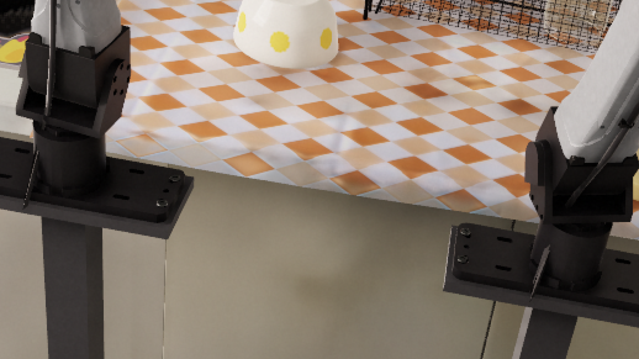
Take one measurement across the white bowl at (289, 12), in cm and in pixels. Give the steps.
Actual span ≈ 11.8 cm
Edges: (235, 22), (336, 22)
Span in pixels = 336 - 235 = 101 px
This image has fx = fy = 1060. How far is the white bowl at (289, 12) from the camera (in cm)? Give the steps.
Depth = focal length * actual span / span in pixels = 1060 * 11.8 / 101 = 123.8 cm
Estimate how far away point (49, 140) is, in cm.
92.6
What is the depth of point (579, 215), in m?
0.91
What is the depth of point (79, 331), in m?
1.05
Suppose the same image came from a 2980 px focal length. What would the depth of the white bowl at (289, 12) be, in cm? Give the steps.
Depth = focal length * actual span / span in pixels = 2980 * 11.8 / 101 = 348.2 cm
